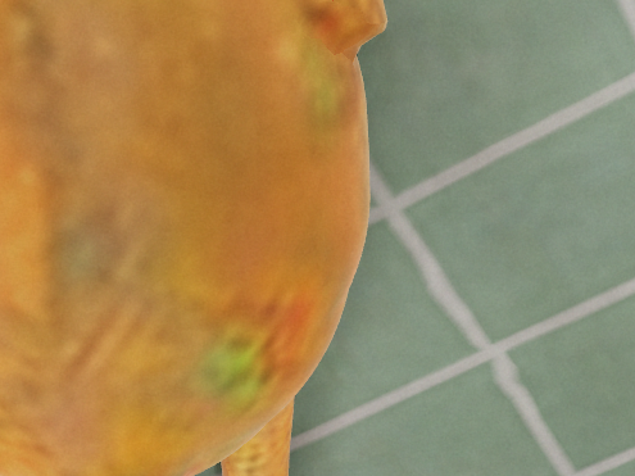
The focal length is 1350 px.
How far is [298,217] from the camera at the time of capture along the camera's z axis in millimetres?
159

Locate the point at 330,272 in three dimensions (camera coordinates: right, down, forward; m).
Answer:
(0.001, 0.004, 0.167)

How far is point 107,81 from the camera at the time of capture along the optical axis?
143 millimetres

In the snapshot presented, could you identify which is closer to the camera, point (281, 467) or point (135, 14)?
point (135, 14)

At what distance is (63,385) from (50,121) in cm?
3.2

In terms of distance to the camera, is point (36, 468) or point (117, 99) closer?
point (117, 99)

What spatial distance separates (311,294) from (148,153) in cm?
3.0

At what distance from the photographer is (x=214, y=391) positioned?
0.16 metres

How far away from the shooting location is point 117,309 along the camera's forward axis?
15.1 cm

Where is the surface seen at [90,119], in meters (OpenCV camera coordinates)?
(-0.024, -0.013, 0.144)

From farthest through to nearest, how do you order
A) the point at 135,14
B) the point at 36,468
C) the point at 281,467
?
the point at 281,467 → the point at 36,468 → the point at 135,14

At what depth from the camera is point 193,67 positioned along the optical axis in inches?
5.75

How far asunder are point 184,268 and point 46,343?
1.8cm

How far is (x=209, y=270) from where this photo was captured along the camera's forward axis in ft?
0.50

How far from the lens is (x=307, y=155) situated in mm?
157

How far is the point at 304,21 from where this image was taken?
0.510 feet
